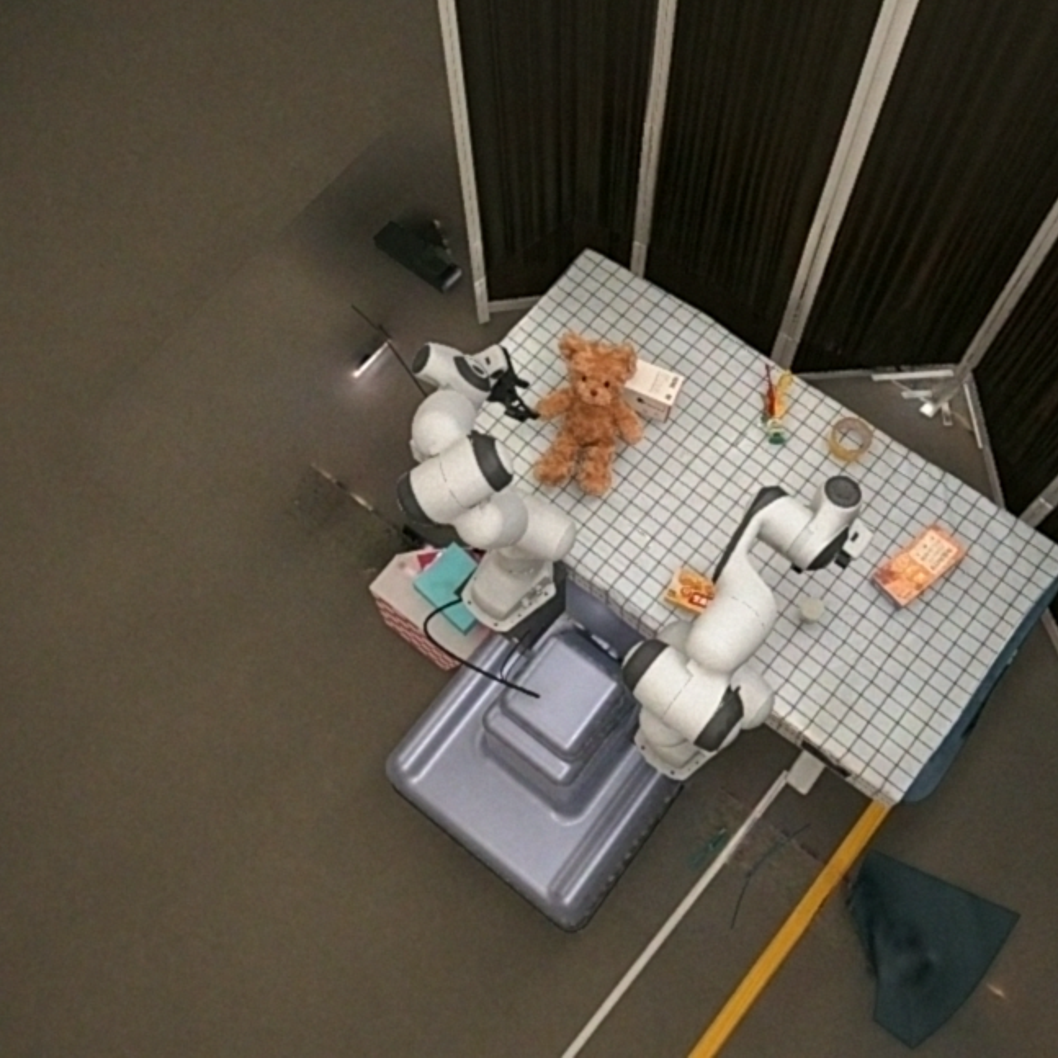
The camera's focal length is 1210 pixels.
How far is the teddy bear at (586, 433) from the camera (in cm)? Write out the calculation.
Physical size ≈ 32.7 cm
Edges: (577, 482), (604, 343)
Size in the image = √((604 − 577)² + (482 − 343)²) = 142 px
Depth = focal length × physical size ÷ size in the image = 1210 × 32.7 ÷ 142 = 278.6 cm
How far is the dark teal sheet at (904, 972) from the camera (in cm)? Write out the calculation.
Physical size ≈ 39.4 cm
Edges: (880, 1026), (945, 881)
Size in the image = √((945 − 880)² + (1026 − 881)²) = 159 px
Depth = focal length × physical size ÷ size in the image = 1210 × 39.4 ÷ 159 = 299.8 cm
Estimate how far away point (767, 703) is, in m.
2.257
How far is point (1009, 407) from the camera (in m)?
3.407
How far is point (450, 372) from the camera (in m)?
2.488
